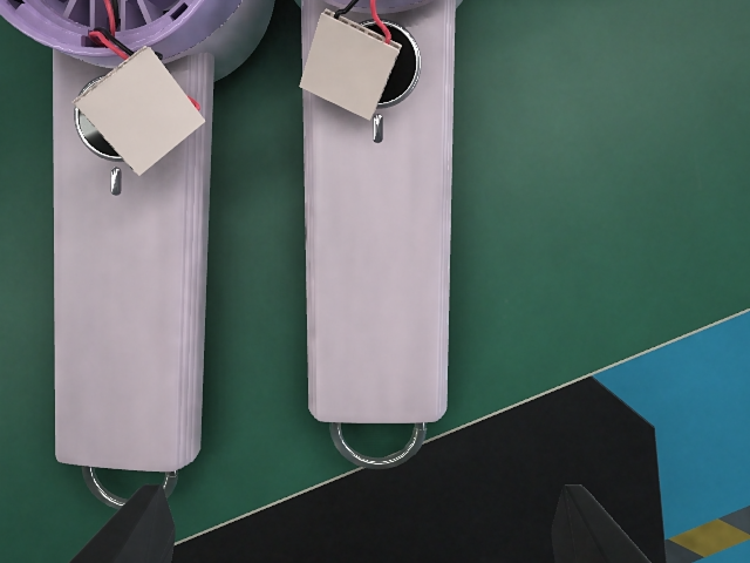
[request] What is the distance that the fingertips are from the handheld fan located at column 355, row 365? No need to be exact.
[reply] ~7 centimetres.
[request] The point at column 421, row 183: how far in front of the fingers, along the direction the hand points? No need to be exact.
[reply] ~9 centimetres.
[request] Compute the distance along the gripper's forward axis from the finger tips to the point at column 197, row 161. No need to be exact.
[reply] ~10 centimetres.
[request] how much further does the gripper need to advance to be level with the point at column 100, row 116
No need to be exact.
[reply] ~6 centimetres.
